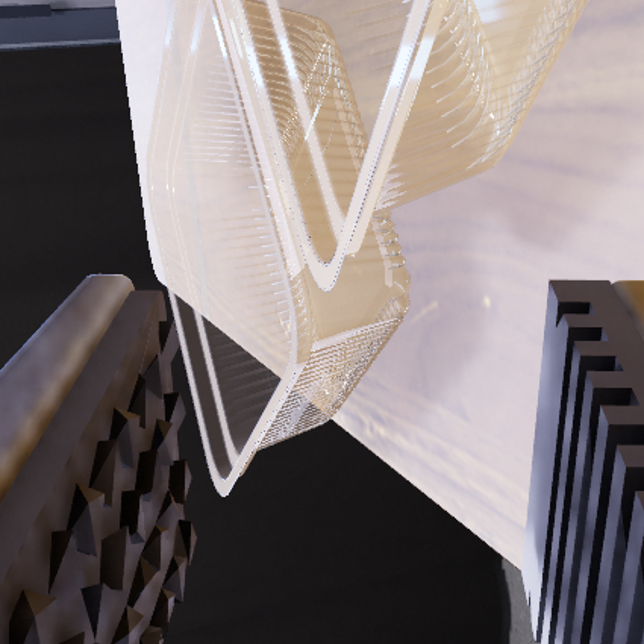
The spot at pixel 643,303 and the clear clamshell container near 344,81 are 17.5 cm apart.
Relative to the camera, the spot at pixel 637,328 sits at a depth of 6.0 cm.
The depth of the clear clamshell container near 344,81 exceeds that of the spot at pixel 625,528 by 18.4 cm.
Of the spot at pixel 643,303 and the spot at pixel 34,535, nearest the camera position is the spot at pixel 34,535.
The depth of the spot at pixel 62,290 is 191.9 cm.
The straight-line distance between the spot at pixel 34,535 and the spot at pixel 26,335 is 196.4 cm.
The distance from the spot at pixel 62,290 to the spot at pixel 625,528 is 193.9 cm.
